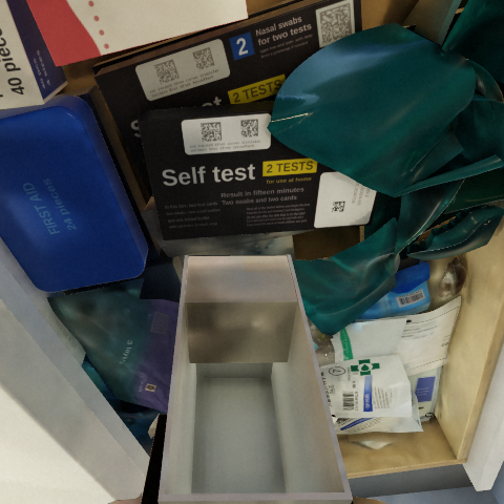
Prompt: what's the in-plane offset to the blue case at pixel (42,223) from the tool tip's line
Report lengths in millimeters.
Response: Lining the jaws up with the blue case requires a translation of 149 mm to the left and 11 mm up.

Prompt: How far must the fingertips go to be at the white packet at pixel (423,342) (millimeters)?
Response: From the end effector fingertips to the white packet at pixel (423,342) it is 388 mm.

Prompt: Robot, how far forward along the approach axis is the blue packet at pixel (403,285) from your fingertips (millimeters)?
Response: The forward offset of the blue packet at pixel (403,285) from the gripper's fingertips along the approach axis is 259 mm.

Prompt: Is the blue packet at pixel (403,285) left or right of the gripper, and by how much (millimeters)?
Response: Measured left/right from the fingertips, the blue packet at pixel (403,285) sits 181 mm to the right.

Prompt: How far forward along the tool axis does the blue case sit relative to the gripper's fingertips (millimeters)?
Response: In the gripper's forward direction, the gap from the tips to the blue case measures 201 mm.

Prompt: How much should the end effector move right or left, up or down, and forward or back to get to the dark green plastic packet at pixel (456,133) (millimeters)?
Response: For the tool tip to get to the dark green plastic packet at pixel (456,133), move it 172 mm to the right, 79 mm up and 207 mm forward.

